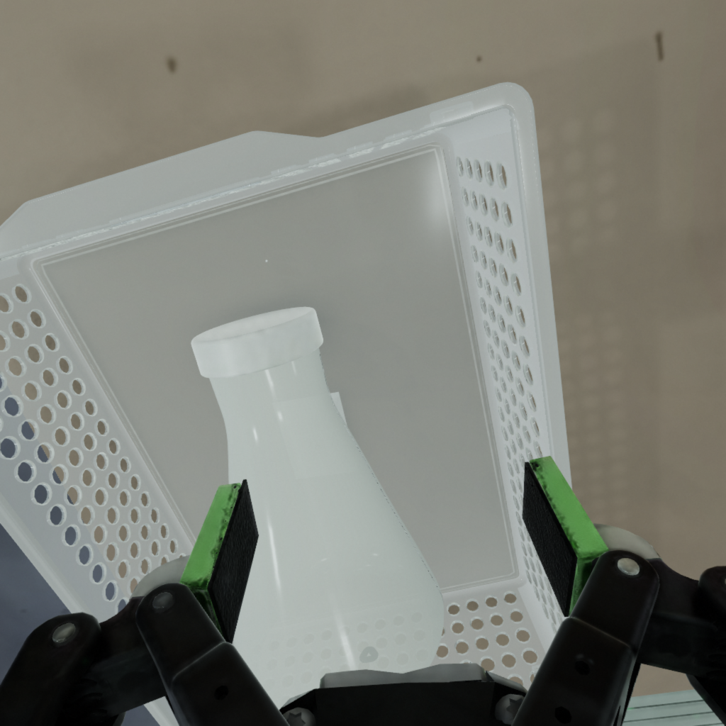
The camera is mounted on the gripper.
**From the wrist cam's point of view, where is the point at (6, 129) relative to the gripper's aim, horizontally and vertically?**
Left: 0.149 meters, then up: 0.106 meters.

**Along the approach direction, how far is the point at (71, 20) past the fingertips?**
Approx. 0.084 meters.

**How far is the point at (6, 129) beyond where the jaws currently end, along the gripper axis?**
Approx. 0.085 meters.

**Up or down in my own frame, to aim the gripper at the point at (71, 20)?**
Up.

